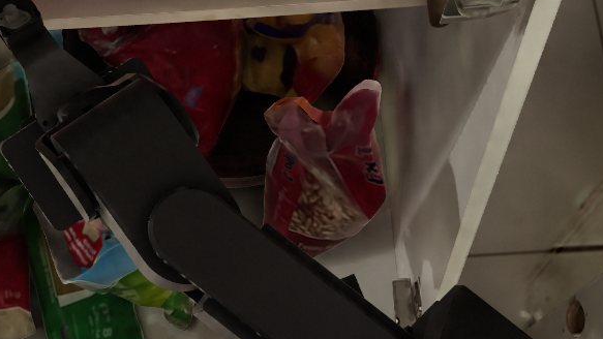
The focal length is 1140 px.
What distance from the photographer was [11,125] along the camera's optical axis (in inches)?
41.43

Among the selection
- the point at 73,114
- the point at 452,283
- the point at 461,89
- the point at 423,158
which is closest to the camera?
the point at 73,114

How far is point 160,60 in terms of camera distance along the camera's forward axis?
3.541 feet

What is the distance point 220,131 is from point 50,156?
0.539 m

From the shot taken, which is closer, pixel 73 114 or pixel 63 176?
pixel 63 176

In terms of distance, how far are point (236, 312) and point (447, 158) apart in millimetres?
275

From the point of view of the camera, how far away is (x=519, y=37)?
55.8cm

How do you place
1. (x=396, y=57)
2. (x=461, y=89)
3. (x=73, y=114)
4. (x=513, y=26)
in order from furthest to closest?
(x=396, y=57)
(x=461, y=89)
(x=73, y=114)
(x=513, y=26)

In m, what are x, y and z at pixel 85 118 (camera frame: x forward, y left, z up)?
(0.602, 0.115, 0.027)

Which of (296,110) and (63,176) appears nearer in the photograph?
(63,176)

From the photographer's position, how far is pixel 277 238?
595mm

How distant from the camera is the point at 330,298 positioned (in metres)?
0.585

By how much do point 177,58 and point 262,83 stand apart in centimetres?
10.2

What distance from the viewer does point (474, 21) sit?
697 mm

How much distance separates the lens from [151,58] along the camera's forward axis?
108.3cm

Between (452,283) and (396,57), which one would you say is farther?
(396,57)

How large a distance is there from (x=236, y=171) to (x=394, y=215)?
0.532 feet

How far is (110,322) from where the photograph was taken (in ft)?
3.409

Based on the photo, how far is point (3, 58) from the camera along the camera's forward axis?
3.664ft

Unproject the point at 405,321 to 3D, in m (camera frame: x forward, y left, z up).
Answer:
(0.955, -0.087, -0.128)

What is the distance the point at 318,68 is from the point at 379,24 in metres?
0.080

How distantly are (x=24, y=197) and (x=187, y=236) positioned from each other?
51.6 centimetres

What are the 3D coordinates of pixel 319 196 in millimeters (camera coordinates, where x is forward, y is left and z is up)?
(1004, -15, -24)
